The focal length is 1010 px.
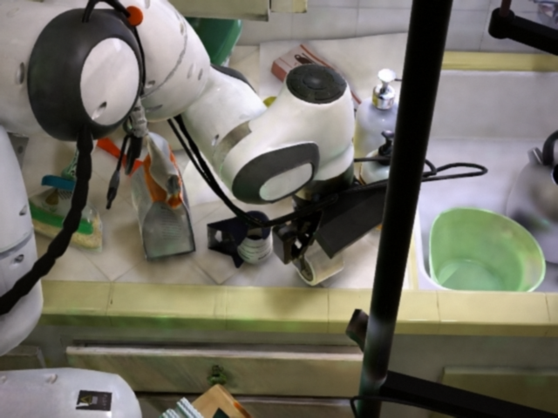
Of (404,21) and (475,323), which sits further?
(404,21)

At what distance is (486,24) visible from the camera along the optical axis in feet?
5.620

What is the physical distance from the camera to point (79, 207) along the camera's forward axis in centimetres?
78.1

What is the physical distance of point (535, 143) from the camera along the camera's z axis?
185.2cm

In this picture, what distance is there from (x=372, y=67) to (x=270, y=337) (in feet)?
1.711

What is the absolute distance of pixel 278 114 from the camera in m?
1.131

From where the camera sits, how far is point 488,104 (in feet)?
5.905

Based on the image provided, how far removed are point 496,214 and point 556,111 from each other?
272mm

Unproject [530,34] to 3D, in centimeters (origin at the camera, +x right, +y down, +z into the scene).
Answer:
(29.6, -20.6, 118.3)

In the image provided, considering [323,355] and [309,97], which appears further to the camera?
[323,355]

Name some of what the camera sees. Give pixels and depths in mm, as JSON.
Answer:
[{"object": "small container", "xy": [241, 237], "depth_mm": 1425}, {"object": "crumpled bag", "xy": [163, 194], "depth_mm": 1385}]

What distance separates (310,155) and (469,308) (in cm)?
40.9

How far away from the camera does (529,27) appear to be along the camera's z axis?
3.884 feet

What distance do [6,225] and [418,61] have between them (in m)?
0.356

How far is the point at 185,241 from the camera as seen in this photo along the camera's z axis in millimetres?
1444

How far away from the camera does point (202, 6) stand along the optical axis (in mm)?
1272

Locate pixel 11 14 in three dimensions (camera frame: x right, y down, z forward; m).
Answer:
(-0.212, -0.154, 0.796)
